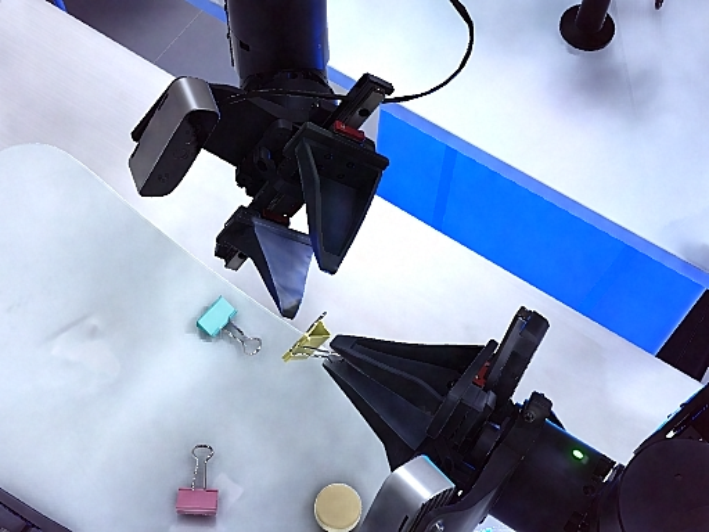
The teal binder clip @ [216, 322] is how far from the pink binder clip @ [198, 502]?
[A] 12.7 centimeters [B] 21.5 centimeters
Answer: [A] 12.7 centimeters
closer one? the pink binder clip @ [198, 502] / the yellow binder clip @ [308, 344]
[A] the pink binder clip [B] the yellow binder clip
Answer: [B] the yellow binder clip
What's the distance from my viewpoint to the teal binder clip @ [216, 322]?
[A] 75.4 centimeters [B] 50.4 centimeters
Answer: [A] 75.4 centimeters
How far from the camera would you say the yellow bottle cap @ [335, 502] is?
[A] 98.7 centimeters [B] 69.6 centimeters
Answer: [B] 69.6 centimeters
Which of the spot at [507, 254] and the spot at [213, 29] is at the front, depth-wise?
[A] the spot at [213, 29] [B] the spot at [507, 254]
Answer: [B] the spot at [507, 254]
Please report the distance between the lens and the spot at [596, 370].
[A] 178.2 centimeters [B] 385.3 centimeters [C] 38.1 centimeters [D] 82.4 centimeters
Answer: [D] 82.4 centimeters
